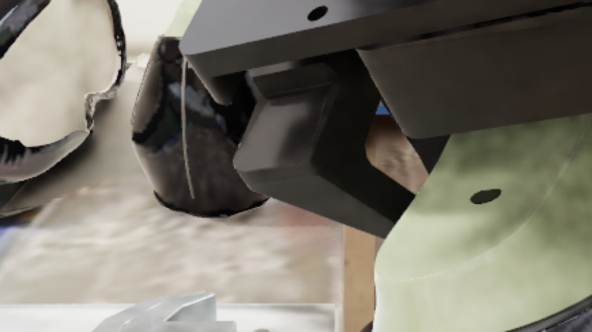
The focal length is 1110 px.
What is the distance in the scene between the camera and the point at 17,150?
18.38 inches

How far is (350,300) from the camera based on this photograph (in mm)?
2179

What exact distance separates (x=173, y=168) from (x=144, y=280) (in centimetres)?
6.8

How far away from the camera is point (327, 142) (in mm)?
221

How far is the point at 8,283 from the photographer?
39.0cm

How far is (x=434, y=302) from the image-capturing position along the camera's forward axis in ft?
0.542

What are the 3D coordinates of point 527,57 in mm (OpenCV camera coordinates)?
(38, -18, 183)

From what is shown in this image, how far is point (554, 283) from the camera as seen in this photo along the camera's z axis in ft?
0.572

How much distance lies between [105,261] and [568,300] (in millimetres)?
260

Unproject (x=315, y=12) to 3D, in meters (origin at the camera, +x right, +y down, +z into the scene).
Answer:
(0.003, -0.027, 0.196)

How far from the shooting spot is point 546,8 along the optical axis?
7.11 inches

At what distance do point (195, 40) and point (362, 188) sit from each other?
0.156 ft

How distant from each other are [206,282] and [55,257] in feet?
0.207

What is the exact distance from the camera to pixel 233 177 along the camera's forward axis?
1.454 feet

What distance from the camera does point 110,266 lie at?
1.325 feet

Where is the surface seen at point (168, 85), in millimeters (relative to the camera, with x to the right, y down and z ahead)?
(-49, -31, 433)

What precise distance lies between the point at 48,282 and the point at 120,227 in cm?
5.8
